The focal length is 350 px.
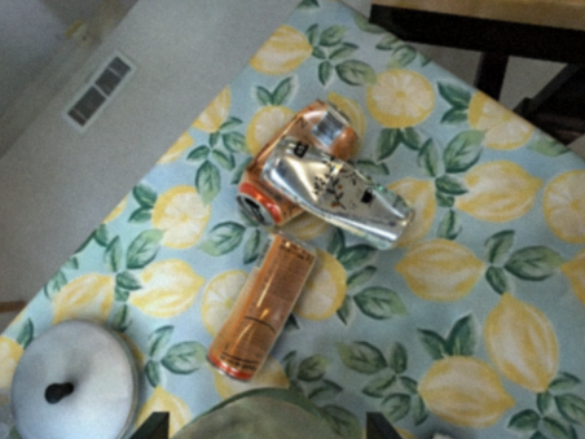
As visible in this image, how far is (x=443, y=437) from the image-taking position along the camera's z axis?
336 millimetres

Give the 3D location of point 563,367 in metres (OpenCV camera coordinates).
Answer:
(0.268, 0.148, 0.355)

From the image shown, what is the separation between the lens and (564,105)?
539mm

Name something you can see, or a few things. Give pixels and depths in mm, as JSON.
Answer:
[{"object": "orange can", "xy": [264, 293], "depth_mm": 338}, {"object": "silver can", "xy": [355, 213], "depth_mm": 347}, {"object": "small saucepan lid", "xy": [92, 408], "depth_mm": 355}]

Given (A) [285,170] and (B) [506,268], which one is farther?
(B) [506,268]

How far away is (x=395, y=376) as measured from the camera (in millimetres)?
363

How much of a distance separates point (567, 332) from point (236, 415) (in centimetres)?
35.5

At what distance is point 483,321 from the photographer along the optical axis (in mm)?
368

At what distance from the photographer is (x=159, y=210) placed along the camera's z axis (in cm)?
42.6

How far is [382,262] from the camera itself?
0.392 meters

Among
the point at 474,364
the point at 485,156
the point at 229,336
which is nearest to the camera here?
the point at 229,336

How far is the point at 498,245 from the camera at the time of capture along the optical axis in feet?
1.270

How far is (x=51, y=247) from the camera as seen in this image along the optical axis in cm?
123.7

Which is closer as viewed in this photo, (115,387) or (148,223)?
(115,387)

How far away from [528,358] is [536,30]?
0.351 m

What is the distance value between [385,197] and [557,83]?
1.177 feet

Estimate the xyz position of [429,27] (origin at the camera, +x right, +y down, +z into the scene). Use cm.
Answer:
(16.1, -22.7, 44.8)

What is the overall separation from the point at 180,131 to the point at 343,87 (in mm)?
995
